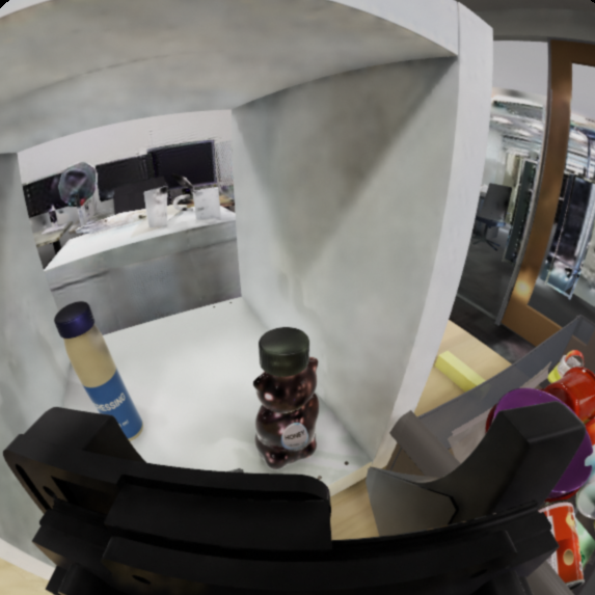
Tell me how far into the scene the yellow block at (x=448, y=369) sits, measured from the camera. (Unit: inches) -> 16.9 inches
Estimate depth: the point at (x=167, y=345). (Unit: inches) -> 17.2 inches
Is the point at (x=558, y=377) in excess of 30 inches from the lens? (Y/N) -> N
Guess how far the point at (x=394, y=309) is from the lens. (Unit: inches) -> 8.2 inches
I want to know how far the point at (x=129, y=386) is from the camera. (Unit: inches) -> 14.0 inches
